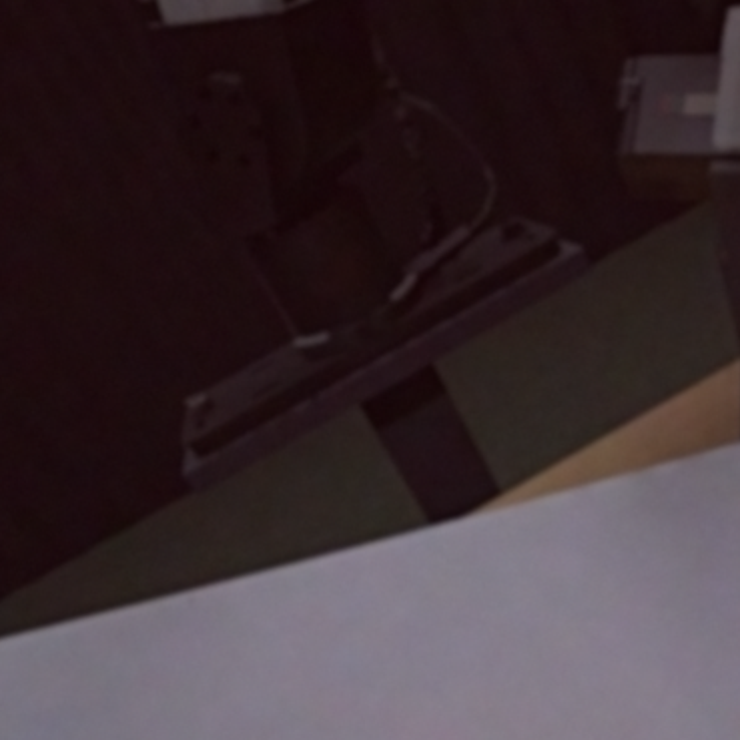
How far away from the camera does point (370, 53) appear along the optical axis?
358mm

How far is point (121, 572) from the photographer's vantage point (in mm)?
1919

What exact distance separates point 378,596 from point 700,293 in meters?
1.631

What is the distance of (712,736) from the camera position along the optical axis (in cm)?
13.0

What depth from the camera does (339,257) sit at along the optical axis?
0.357 m

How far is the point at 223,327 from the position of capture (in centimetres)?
204.5

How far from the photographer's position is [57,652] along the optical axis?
29.8cm

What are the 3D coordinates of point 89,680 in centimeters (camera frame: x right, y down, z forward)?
(-9.5, 10.7, 26.6)

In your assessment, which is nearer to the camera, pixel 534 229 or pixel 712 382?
pixel 712 382

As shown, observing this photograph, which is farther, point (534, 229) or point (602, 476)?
point (534, 229)

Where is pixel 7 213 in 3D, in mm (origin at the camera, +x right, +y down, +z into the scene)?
(-803, -336, 1922)

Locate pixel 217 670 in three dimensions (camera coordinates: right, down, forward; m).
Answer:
(-0.045, 0.091, 0.233)

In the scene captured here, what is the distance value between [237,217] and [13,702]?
8.05 inches

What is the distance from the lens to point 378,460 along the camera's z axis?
1.750 meters

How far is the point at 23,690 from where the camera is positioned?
11.18 inches

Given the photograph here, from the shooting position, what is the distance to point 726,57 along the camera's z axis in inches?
5.31

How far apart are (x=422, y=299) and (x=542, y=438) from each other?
114.4 cm

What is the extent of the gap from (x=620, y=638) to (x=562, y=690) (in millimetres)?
18

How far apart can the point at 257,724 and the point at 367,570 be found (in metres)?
0.058

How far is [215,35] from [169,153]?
1.696 meters
